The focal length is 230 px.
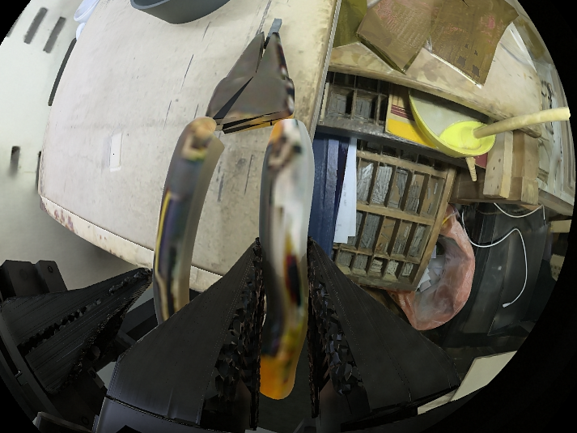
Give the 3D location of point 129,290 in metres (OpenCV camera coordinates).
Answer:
(-0.067, 0.032, 0.077)

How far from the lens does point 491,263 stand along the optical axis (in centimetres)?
42.2

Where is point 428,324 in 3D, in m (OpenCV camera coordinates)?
(0.336, 0.262, 0.442)

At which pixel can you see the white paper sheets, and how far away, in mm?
(346,209), 425 mm

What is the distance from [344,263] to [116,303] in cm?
46.0

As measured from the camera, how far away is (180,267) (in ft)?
0.274

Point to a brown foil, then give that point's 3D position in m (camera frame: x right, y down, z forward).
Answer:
(466, 47), at (0.215, -0.202, 0.163)

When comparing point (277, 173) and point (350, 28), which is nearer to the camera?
point (277, 173)

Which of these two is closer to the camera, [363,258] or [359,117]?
[359,117]

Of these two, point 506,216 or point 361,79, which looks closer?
point 361,79

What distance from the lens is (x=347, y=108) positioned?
12.54 inches

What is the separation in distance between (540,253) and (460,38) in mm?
690

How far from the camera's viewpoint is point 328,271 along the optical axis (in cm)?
6.8

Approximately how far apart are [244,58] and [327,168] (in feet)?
1.076

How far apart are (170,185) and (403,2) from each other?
0.320 meters

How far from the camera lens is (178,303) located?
84mm

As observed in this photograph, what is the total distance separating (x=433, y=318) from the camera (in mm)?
451

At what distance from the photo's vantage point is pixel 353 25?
0.188 meters

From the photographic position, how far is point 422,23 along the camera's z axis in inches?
6.70
